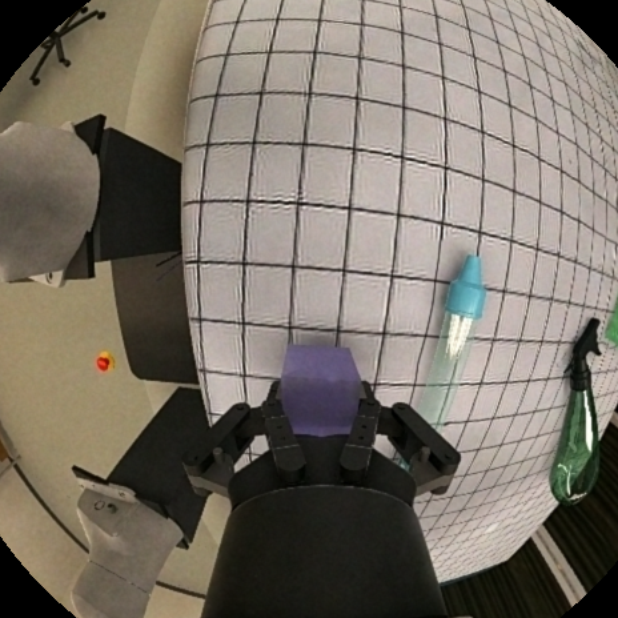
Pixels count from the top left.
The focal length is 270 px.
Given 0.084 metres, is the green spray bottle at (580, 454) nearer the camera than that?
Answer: Nope.
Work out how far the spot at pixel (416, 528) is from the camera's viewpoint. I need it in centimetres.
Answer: Around 5.9 centimetres.
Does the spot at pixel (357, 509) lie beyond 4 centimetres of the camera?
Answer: Yep.
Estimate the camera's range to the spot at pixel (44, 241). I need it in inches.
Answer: Around 5.8 inches.
